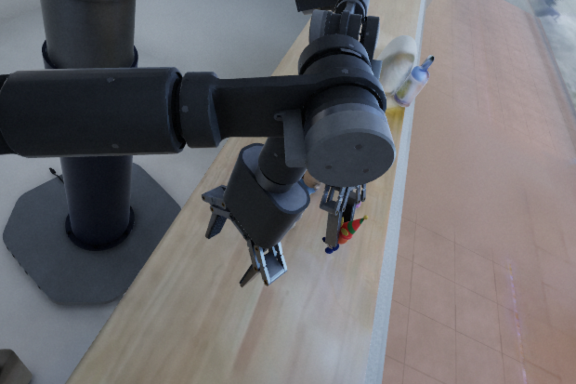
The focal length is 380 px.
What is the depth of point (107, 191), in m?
1.04
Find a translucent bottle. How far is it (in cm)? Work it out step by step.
Location: (404, 98)
Edge pixels: (398, 104), (416, 81)
Apparent size = √((416 - 398)² + (104 - 81)²) = 29 px
Real size ≈ 9.1 cm
Distance from the camera = focal length · real size / apparent size = 380 · 9.1 / 29 = 119.2 cm
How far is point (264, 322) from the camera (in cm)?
60.5
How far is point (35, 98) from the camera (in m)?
0.23
